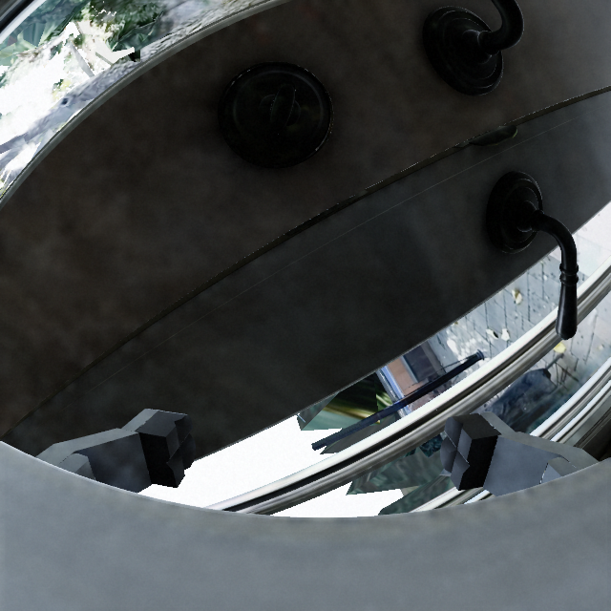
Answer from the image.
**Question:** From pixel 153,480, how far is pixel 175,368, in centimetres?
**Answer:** 14.0 cm

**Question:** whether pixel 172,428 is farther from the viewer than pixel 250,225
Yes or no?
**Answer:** no

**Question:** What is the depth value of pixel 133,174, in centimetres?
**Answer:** 14.1 cm

